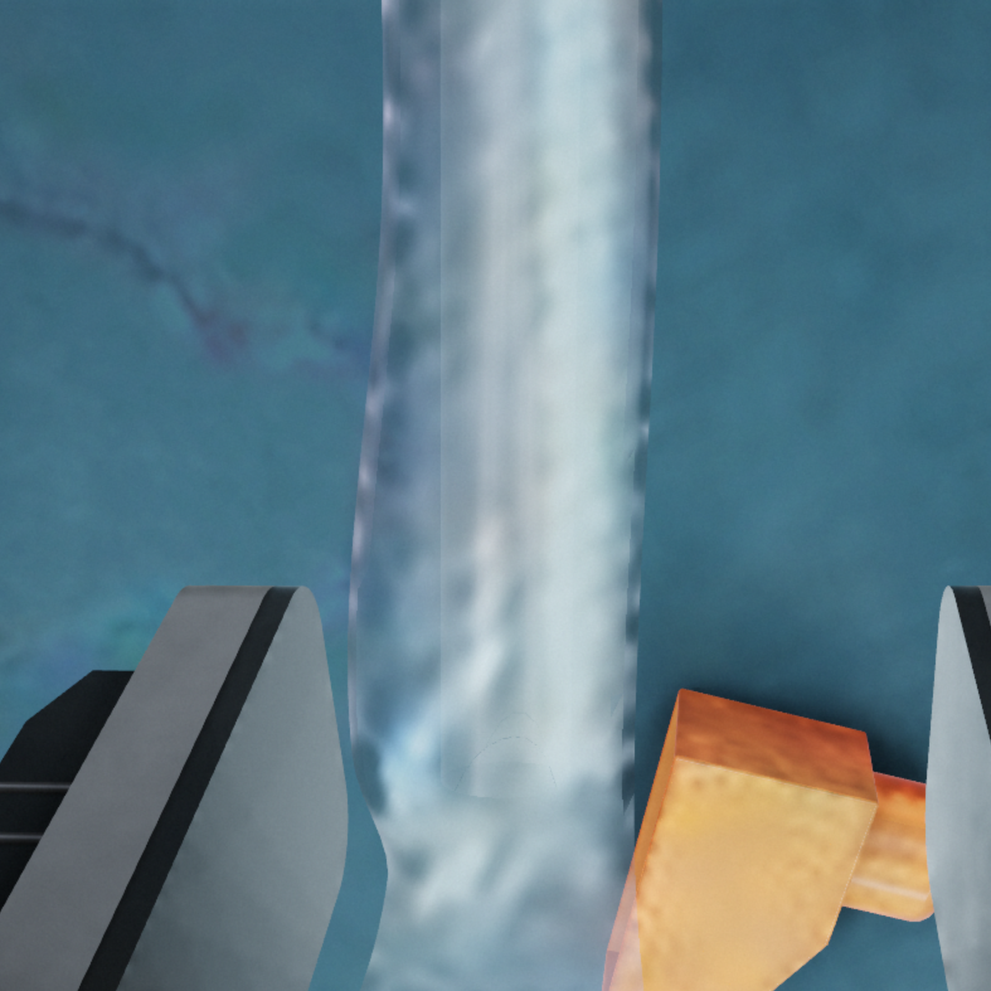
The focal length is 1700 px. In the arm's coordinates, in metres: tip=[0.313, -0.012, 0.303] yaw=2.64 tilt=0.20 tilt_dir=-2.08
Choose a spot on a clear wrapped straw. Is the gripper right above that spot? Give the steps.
Clear wrapped straw: at (559, 353)
Going straight down, the gripper lands at: (694, 230)
Gap right in the image ≈ -0.007 m
Gap up in the image ≈ 0.015 m (as if seen from straight overhead; perspective puts the point's pixel below the landing spot)
Image right, in the arm's axes = (cos(yaw), sin(yaw)) = (cos(2.64), sin(2.64)) = (-0.877, 0.481)
Image up, in the arm's axes = (-sin(yaw), cos(yaw)) = (-0.481, -0.877)
Move = gap right × image right + gap up × image up = -0.007 × (-0.877, 0.481) + 0.015 × (-0.481, -0.877) = (-0.001, -0.017) m
Goal = tip + move = (0.313, -0.012) + (-0.001, -0.017) = (0.312, -0.029) m
Length of the move = √((-0.001)² + (-0.017)²) = 0.017 m
Lined up (within 0.02 m)? 0.017 < 0.02, so yes
